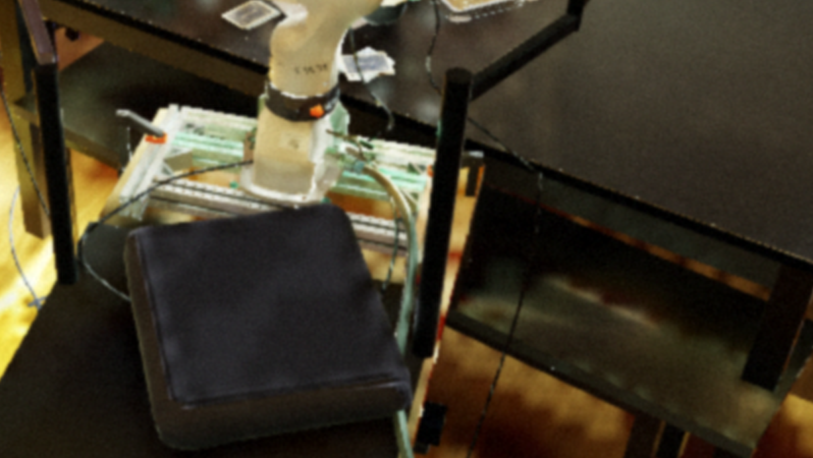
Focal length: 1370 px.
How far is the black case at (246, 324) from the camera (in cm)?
196.8
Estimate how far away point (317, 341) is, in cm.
191.5
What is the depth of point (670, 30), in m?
2.653
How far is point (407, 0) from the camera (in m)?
2.628
